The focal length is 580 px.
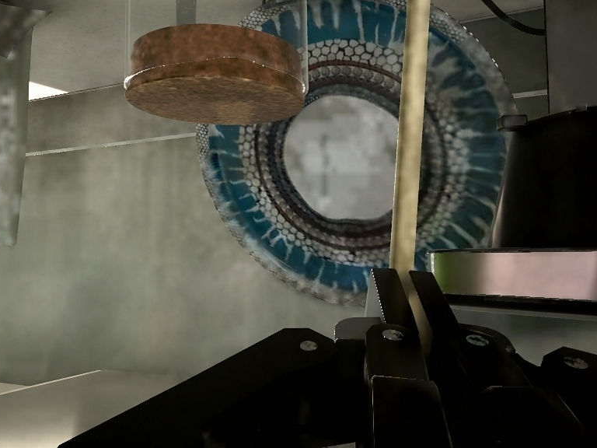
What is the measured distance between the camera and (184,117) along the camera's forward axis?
15.78 inches

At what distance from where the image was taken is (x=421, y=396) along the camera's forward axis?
9.4 cm

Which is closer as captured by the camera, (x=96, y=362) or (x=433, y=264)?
(x=433, y=264)

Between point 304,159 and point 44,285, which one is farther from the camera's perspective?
point 44,285

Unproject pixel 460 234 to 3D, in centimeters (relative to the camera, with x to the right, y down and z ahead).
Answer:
(20.2, 1.3, 72.6)

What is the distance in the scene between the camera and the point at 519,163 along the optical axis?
36.0 cm

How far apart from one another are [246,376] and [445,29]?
1.932ft

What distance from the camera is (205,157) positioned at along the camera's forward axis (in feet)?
2.646

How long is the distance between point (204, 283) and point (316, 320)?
20.2 cm

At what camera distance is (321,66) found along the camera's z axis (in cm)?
69.5

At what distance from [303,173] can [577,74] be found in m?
0.373

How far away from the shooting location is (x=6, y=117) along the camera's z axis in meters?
0.671

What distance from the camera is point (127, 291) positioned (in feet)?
3.270

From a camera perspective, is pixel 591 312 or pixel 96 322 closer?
pixel 591 312

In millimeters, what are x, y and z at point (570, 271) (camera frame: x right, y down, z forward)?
(139, 24, 298)

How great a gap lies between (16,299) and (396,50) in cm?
87.0

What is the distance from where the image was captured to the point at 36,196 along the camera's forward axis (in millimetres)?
1103
